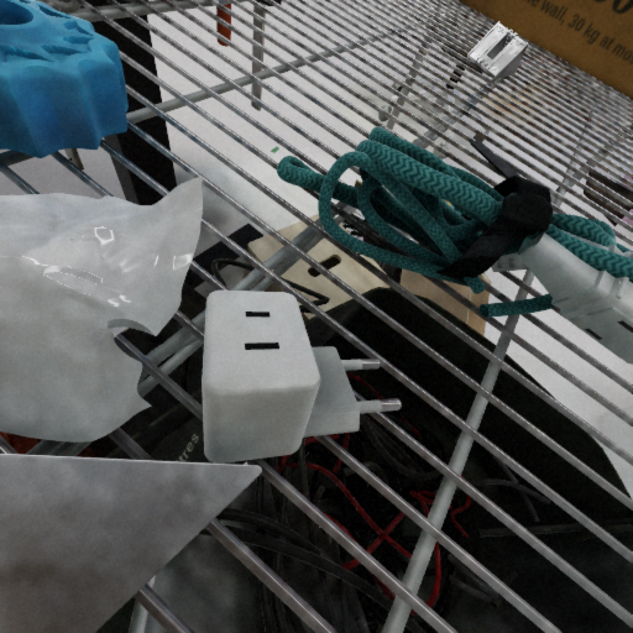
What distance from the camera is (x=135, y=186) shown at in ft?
1.70

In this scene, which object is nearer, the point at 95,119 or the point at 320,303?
the point at 95,119

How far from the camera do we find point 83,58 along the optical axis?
0.12 metres

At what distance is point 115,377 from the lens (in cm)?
7.9

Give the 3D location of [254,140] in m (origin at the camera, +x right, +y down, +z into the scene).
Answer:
(-0.263, -0.742, 1.307)

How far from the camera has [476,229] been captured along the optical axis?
5.24 inches

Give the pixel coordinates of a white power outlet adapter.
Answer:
[240,385]

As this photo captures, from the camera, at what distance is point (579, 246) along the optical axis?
119 mm

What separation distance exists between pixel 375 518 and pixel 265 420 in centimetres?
24.8

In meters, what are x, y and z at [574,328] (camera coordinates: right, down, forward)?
(1.012, 0.046, 1.218)

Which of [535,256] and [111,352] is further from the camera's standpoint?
[535,256]

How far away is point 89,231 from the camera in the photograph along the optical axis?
0.275 feet

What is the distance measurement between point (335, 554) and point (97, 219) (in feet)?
0.70

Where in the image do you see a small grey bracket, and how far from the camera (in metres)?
[509,59], 0.316 metres

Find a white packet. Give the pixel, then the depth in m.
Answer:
[104,265], 0.081 m

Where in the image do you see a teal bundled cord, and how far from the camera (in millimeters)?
(522, 207), 119 millimeters

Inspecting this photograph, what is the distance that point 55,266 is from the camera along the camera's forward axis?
2.94 inches

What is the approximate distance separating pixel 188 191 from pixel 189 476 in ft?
0.29

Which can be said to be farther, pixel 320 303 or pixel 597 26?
pixel 597 26

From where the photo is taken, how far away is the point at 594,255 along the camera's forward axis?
11.7 centimetres

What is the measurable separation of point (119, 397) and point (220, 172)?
4.129 ft
